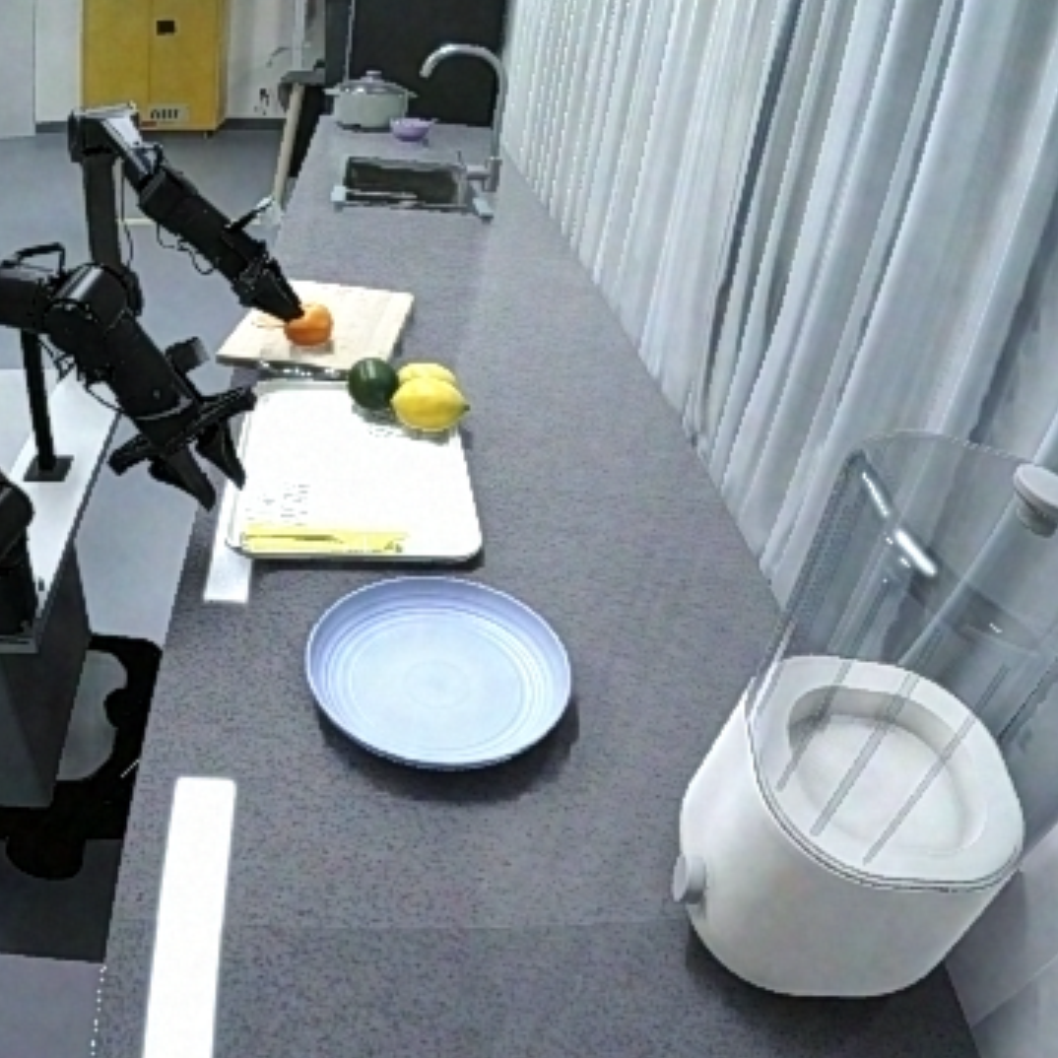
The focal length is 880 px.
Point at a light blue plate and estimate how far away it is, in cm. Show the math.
Position in the image: (429, 633)
Endpoints: (308, 673), (569, 673)
Span in pixels = 569 - 308 = 261 px
Actual span ≈ 21.8 cm
Depth = focal length · actual span / span in pixels = 880 · 21.8 / 261 = 73.5 cm
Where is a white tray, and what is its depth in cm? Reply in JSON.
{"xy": [285, 447], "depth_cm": 100.5}
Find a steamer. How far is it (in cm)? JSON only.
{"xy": [793, 896], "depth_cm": 47.2}
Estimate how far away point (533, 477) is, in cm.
102.6
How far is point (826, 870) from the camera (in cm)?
45.0
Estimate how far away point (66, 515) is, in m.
1.034
